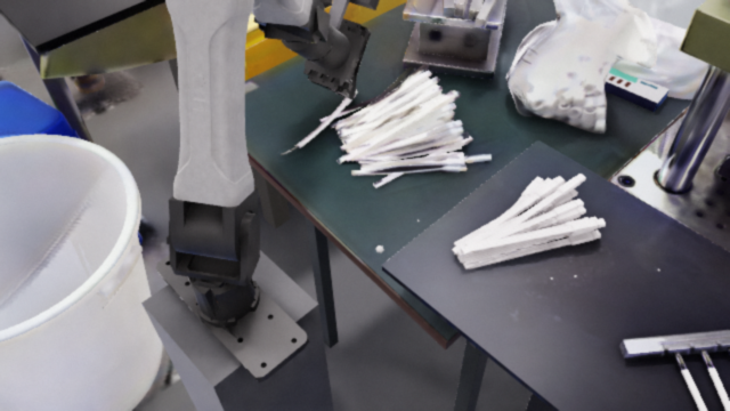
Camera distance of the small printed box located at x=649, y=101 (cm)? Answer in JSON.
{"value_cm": 99.2}
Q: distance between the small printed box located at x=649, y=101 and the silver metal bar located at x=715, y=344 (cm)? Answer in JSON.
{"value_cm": 46.4}
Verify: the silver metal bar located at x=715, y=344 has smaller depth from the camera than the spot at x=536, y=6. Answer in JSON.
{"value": true}
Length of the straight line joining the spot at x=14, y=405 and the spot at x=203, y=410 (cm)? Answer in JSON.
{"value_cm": 72.4}
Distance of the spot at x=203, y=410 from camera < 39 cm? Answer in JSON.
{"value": false}
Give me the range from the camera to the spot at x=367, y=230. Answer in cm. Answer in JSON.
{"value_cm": 85.8}
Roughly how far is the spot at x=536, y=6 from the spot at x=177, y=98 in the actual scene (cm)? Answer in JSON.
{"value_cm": 162.1}
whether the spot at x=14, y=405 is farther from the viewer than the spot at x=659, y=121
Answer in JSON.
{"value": true}
